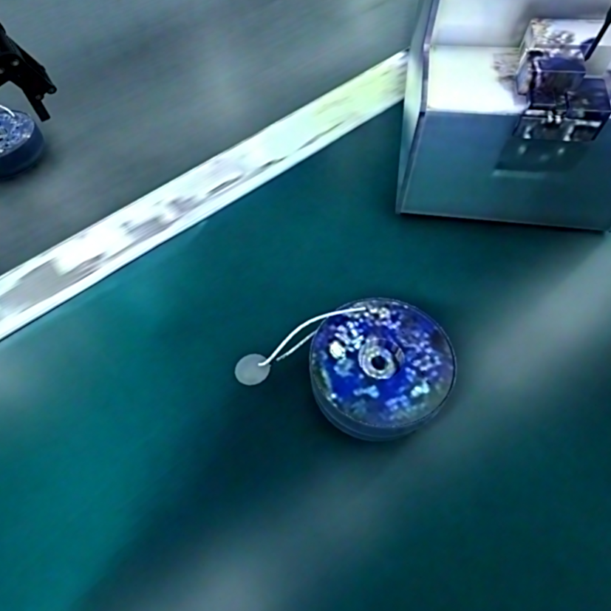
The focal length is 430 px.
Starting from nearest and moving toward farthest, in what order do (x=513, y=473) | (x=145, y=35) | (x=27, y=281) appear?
1. (x=513, y=473)
2. (x=27, y=281)
3. (x=145, y=35)

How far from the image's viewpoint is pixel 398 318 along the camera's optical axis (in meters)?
0.206

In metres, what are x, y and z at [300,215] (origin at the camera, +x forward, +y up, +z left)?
(0.298, 0.062, 0.004)

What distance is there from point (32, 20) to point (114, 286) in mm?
422

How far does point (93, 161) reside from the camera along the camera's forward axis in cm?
35.1

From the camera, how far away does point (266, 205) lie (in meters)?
0.304

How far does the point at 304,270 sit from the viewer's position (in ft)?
0.895

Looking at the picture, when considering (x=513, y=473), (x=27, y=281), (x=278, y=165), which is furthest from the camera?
(x=278, y=165)

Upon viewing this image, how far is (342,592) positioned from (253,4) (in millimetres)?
546

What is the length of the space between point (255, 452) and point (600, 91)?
0.245 m

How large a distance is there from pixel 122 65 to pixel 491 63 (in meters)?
0.353

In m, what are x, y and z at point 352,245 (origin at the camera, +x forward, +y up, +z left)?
(0.283, 0.038, -0.030)

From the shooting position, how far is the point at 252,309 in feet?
0.847

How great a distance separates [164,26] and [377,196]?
0.338 metres

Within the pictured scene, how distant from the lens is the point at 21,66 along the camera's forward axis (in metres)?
0.266

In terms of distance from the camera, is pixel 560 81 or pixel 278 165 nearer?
pixel 560 81

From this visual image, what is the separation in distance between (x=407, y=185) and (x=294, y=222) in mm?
76

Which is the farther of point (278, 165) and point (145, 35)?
point (145, 35)

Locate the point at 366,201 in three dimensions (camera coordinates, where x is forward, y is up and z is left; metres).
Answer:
(0.303, 0.072, -0.042)

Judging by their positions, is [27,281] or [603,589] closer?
[603,589]

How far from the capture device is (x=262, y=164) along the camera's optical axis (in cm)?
32.4

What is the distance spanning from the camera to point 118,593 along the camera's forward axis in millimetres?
179

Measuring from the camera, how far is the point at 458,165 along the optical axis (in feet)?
0.830
